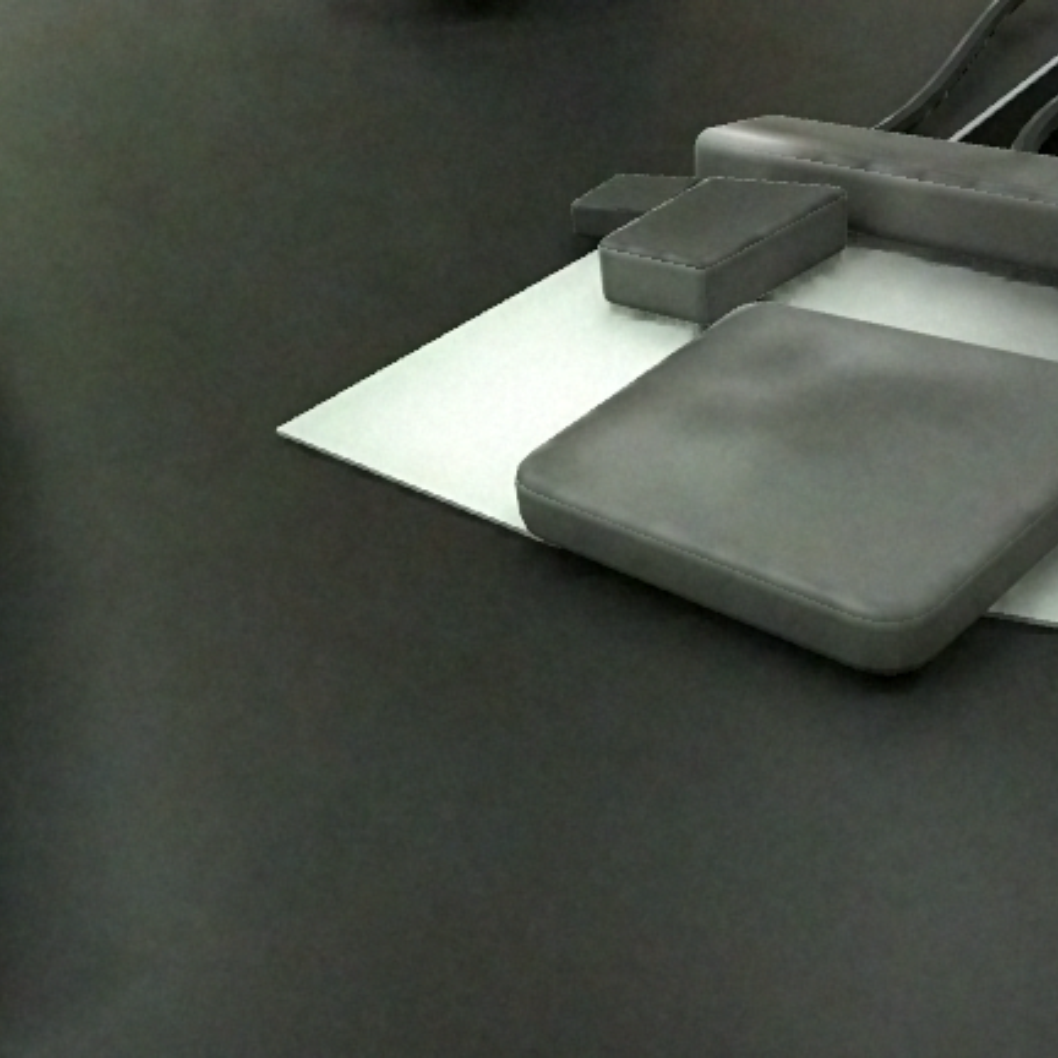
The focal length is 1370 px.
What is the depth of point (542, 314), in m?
0.282
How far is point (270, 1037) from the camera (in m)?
0.151
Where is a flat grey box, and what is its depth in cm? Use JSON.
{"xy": [863, 500], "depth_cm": 19.3}
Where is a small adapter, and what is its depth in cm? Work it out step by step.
Position in the image: (679, 251)
Opposite edges: (617, 304), (825, 186)
Apparent size = √((825 - 617)² + (304 - 186)²) = 239 px
Physical size ≈ 4.9 cm
Distance = focal length · physical size / apparent size = 1370 · 4.9 / 239 = 28.1 cm
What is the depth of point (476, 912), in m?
0.161
